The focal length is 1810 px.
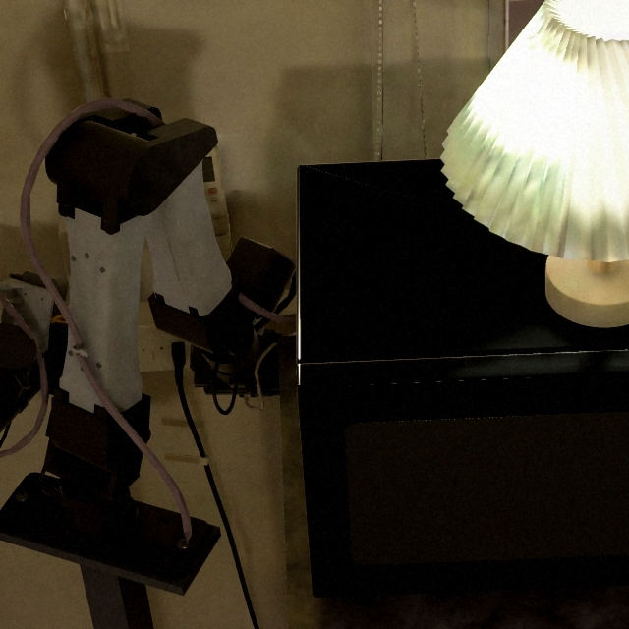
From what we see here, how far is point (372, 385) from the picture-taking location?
137.2cm

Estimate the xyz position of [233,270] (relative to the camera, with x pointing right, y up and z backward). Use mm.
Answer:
(-80, 43, -1793)

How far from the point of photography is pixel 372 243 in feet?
4.937

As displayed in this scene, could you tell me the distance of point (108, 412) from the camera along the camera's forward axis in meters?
1.611

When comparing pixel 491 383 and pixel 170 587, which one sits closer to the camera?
pixel 491 383

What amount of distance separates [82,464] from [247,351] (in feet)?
0.696

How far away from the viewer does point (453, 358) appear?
138.8cm

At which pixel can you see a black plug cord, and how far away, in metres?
(180,352), 2.011 metres

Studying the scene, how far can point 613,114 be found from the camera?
124.7 centimetres

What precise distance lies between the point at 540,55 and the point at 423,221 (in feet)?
0.958

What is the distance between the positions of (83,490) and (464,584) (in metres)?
0.376

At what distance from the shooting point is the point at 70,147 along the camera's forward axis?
1.526 m

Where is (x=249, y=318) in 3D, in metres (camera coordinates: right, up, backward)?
(-0.065, -0.004, -1.793)

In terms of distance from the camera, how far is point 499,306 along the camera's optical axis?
56.41 inches

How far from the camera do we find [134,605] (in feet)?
5.849

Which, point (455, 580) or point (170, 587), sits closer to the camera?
point (455, 580)

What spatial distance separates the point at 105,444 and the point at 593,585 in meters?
0.447

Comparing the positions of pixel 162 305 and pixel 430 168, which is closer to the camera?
pixel 430 168
